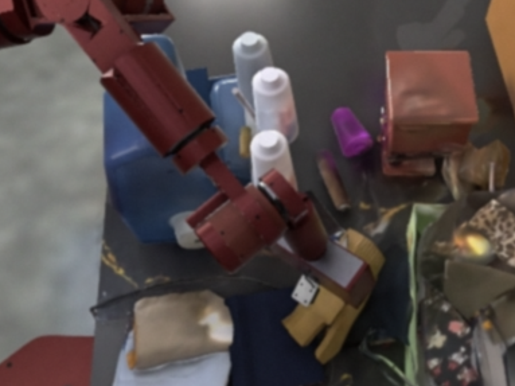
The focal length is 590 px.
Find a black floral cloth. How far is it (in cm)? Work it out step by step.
Position in the image: (452, 375)
Edges: (423, 357), (474, 345)
Apparent size = √((474 − 423)² + (357 − 345)²) = 52 px
Physical size ≈ 7.0 cm
Distance = focal length × physical size / apparent size = 590 × 7.0 / 52 = 79.4 cm
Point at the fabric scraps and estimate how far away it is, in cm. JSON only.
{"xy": [490, 234], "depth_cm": 84.4}
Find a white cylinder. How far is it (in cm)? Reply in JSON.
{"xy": [272, 113], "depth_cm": 79.5}
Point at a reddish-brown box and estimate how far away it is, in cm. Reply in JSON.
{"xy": [421, 116], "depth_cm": 87.9}
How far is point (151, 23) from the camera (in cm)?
64.4
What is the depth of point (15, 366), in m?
1.43
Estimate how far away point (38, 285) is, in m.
1.77
